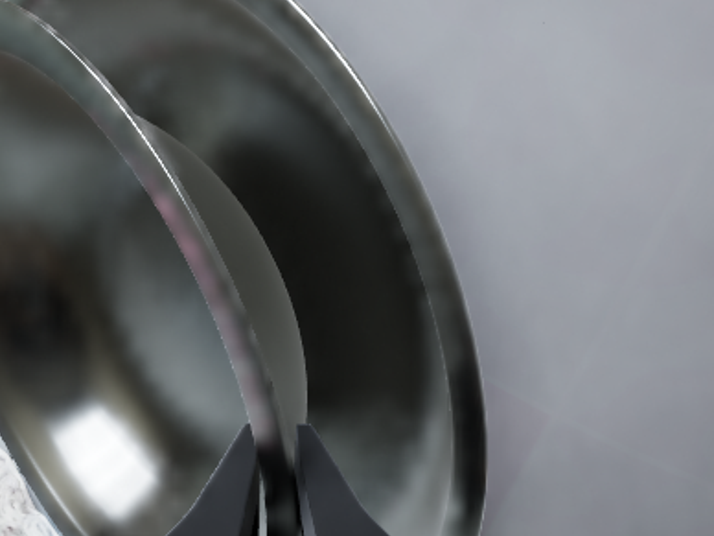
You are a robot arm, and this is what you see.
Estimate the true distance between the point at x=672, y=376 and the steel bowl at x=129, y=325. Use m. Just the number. 0.154
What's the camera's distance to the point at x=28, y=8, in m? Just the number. 0.130
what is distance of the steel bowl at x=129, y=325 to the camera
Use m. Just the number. 0.178
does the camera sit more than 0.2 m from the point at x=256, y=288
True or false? False.
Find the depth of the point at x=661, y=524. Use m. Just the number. 0.110
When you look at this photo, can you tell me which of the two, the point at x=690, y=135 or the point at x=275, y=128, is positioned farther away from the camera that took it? point at x=275, y=128
